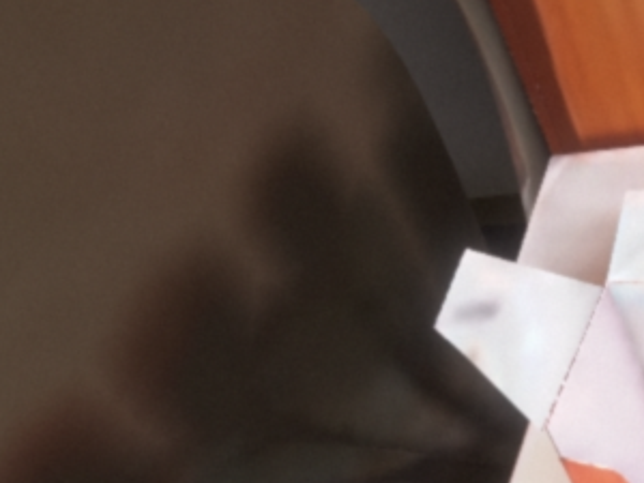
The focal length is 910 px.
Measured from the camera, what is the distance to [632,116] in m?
0.89

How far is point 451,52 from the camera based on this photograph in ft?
6.85

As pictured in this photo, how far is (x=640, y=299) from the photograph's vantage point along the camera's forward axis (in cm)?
60.5

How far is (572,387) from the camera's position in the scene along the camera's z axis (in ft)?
1.86

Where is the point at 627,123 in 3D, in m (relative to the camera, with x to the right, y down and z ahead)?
(0.301, -0.116, 0.900)

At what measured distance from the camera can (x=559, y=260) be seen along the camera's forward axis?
81.3cm

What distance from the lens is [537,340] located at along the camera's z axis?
23.11 inches

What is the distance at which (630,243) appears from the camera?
0.63m

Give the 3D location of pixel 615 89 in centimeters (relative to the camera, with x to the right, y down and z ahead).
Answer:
(28.2, -14.7, 87.9)

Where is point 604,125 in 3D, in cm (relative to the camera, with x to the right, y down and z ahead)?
(28.2, -11.6, 91.3)

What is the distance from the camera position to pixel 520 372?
57.5 cm

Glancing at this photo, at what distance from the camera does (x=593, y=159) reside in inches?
35.60
